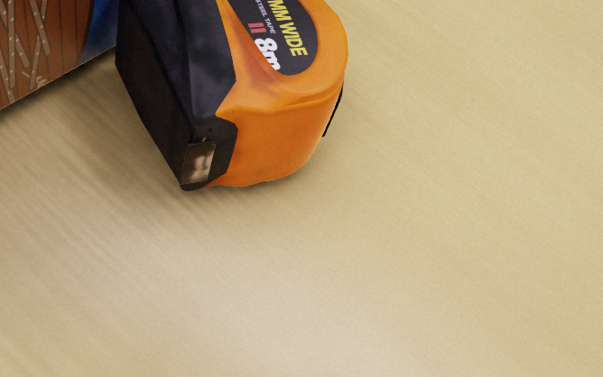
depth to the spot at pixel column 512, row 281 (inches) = 12
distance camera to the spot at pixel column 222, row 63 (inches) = 10
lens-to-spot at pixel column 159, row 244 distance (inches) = 10
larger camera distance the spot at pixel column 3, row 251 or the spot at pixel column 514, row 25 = spot at pixel column 514, row 25
